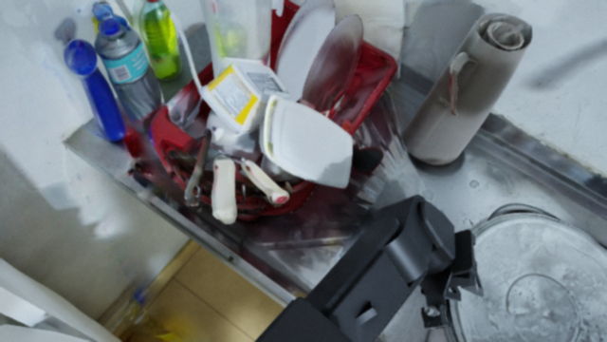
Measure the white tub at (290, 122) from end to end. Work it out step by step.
Real size ≈ 14.8 cm
Endpoints: (259, 126), (351, 159)
Size in pixels = √((351 − 259)² + (159 − 126)²) = 98 px
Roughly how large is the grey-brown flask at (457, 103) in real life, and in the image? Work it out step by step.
Real size ≈ 28.8 cm
Endpoints: (420, 160), (516, 17)
Size in pixels = √((516 − 420)² + (160 − 17)²) = 172 px
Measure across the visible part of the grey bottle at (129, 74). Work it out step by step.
Real size ≈ 6.7 cm
Endpoints: (111, 83), (150, 64)
Size in pixels = √((150 − 111)² + (83 − 64)²) = 43 px
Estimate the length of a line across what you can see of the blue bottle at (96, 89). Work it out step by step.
Real size ≈ 4.0 cm
Endpoints: (85, 95), (108, 83)
Size in pixels = √((108 − 85)² + (95 − 83)²) = 26 px
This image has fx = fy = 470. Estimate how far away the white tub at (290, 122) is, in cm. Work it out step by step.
Distance = focal length × real size / size in pixels = 470 × 14.8 / 98 = 71.0 cm
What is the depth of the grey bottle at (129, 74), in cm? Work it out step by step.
Distance = focal length × real size / size in pixels = 470 × 6.7 / 43 = 73.2 cm
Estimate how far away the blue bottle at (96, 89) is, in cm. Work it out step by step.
Distance = focal length × real size / size in pixels = 470 × 4.0 / 26 = 72.3 cm
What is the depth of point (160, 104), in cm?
81.2
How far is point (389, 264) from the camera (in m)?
0.521
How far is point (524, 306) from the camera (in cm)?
76.7
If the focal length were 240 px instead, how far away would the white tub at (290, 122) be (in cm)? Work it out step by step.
Distance = focal length × real size / size in pixels = 240 × 14.8 / 98 = 36.2 cm
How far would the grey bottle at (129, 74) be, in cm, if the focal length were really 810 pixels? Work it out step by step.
Distance = focal length × real size / size in pixels = 810 × 6.7 / 43 = 126.2 cm
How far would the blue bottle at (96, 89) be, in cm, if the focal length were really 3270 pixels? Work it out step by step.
Distance = focal length × real size / size in pixels = 3270 × 4.0 / 26 = 503.1 cm
